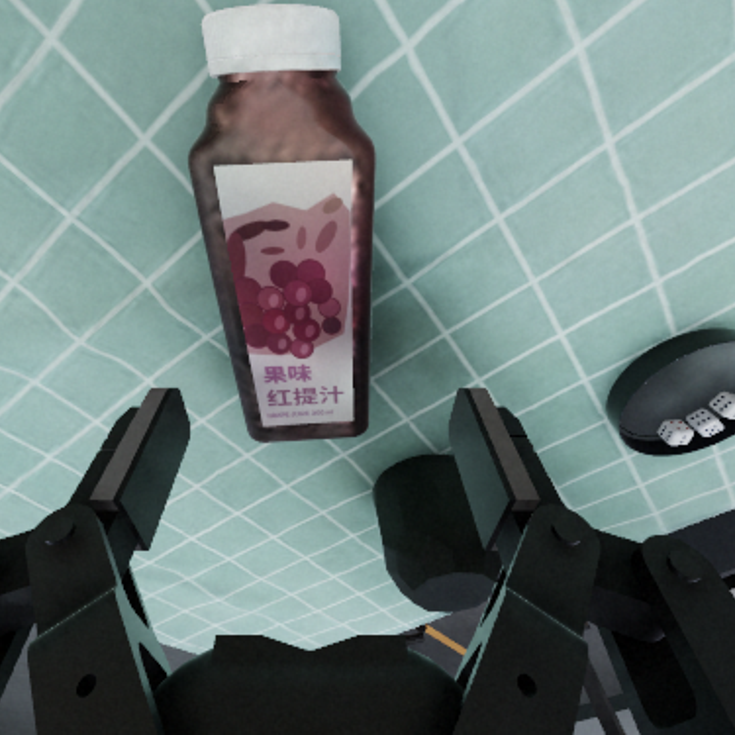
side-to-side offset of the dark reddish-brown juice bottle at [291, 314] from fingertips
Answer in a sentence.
I need to move sideways to line up with the dark reddish-brown juice bottle at [291, 314], and the move is 11 mm left.
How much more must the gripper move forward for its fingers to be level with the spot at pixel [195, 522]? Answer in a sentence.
The spot at pixel [195, 522] lies ahead of the gripper tips, along the gripper axis, by 62 mm.
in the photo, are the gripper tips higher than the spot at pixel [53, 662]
Yes.
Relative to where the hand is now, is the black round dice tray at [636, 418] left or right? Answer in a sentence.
With respect to the fingers, the black round dice tray is located on the right.
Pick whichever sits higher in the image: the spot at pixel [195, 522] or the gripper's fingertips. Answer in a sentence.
In the image, the gripper's fingertips appear higher than the spot at pixel [195, 522].
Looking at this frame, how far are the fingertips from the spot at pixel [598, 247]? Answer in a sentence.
Measured from the fingertips, the spot at pixel [598, 247] is 152 mm away.
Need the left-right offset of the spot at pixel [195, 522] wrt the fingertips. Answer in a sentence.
The left-right offset of the spot at pixel [195, 522] with respect to the end effector is 95 mm left.
